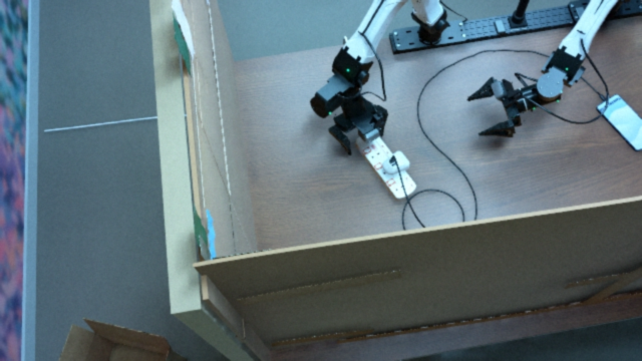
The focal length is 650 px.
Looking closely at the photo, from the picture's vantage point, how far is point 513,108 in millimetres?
1555

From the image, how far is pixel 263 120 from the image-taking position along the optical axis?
1760mm

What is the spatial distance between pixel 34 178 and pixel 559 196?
1910 millimetres

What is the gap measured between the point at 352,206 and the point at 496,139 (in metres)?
0.421

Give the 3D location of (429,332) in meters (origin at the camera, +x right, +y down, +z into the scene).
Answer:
(0.255, 0.357, 1.529)

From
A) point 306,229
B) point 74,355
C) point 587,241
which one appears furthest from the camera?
point 74,355

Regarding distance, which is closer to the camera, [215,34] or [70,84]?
[215,34]

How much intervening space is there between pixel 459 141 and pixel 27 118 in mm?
1732

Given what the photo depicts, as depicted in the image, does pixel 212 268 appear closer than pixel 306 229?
Yes

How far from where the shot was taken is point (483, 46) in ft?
5.990

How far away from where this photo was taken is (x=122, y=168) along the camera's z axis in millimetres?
2537

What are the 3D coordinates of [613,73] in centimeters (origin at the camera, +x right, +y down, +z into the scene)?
(79.8, -29.2, 177.8)

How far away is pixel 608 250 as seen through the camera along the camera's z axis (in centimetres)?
103.9

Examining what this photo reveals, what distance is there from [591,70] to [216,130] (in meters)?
1.133

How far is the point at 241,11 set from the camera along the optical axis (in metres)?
2.805

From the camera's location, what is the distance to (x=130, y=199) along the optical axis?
2.487 m

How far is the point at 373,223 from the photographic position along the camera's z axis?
163.7 cm

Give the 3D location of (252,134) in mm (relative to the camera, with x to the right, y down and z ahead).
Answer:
(-184, -122, 1745)

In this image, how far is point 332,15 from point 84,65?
1.063m

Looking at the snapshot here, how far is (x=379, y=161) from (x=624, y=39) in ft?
2.594

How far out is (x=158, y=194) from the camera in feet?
8.172

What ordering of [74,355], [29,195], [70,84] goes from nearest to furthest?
[74,355]
[29,195]
[70,84]

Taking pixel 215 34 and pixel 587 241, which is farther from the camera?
pixel 215 34
